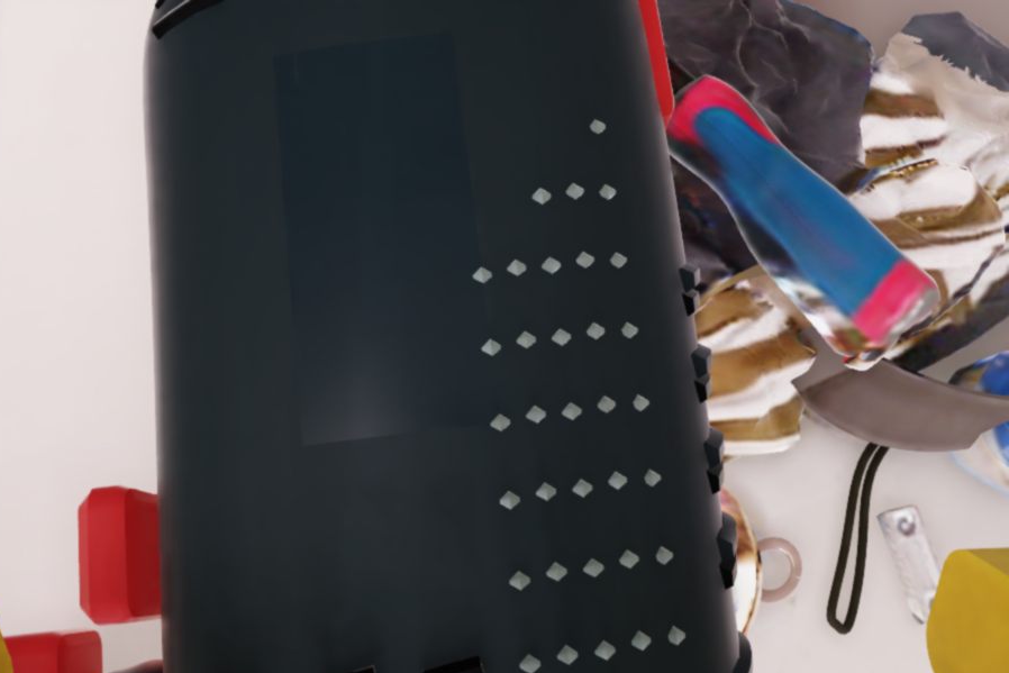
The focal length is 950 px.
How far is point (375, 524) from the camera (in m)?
0.103
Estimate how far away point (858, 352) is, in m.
0.343
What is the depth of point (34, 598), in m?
0.149
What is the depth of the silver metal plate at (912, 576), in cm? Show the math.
Physical span ≈ 1.7 cm
Edges: (896, 570), (937, 556)
Span in the image = √((937 − 896)² + (570 − 556)²) = 43 px
Depth = focal length × physical span ÷ span in the image = 950 × 1.7 ÷ 43 = 37.6 cm
